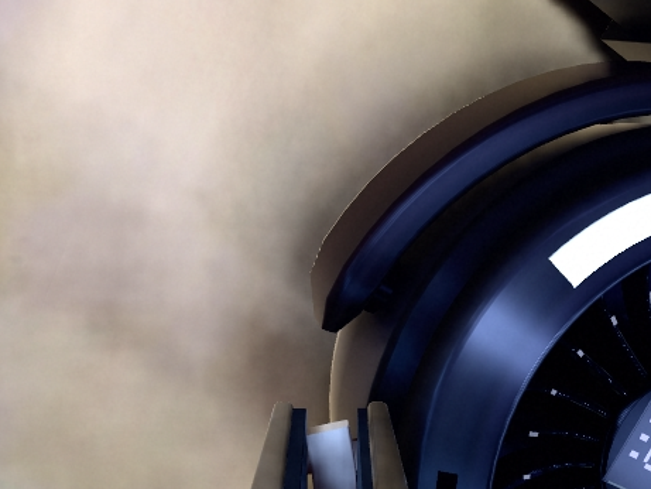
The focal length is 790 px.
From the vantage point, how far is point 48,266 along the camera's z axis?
0.25 meters

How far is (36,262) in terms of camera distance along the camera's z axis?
249mm

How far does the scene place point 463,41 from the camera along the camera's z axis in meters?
0.27

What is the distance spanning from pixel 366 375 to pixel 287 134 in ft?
0.29

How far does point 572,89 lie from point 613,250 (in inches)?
1.80

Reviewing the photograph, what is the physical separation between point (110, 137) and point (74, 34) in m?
0.03

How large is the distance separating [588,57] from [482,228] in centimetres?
12.1

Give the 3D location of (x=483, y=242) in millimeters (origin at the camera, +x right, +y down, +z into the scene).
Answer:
(41, -1, 204)

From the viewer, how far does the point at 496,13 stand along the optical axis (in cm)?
27.6

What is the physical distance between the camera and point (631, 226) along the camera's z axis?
0.20 m

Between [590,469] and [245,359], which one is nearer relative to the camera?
[590,469]

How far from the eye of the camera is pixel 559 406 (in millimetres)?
236

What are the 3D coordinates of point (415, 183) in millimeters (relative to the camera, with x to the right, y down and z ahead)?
(24, -16, 208)

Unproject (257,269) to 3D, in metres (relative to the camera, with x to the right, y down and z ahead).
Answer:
(-0.023, 0.008, 0.272)

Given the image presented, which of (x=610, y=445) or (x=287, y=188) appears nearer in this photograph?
(x=610, y=445)

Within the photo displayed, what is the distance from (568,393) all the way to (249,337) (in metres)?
0.11

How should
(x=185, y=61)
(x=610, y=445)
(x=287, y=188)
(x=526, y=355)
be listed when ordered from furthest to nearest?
(x=287, y=188)
(x=185, y=61)
(x=610, y=445)
(x=526, y=355)

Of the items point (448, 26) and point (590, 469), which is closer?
point (590, 469)

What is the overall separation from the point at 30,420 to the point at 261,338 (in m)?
0.08

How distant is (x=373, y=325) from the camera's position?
0.728 feet

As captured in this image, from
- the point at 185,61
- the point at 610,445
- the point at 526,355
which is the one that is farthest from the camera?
the point at 185,61

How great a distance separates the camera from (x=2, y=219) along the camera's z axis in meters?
0.24

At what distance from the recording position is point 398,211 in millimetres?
208
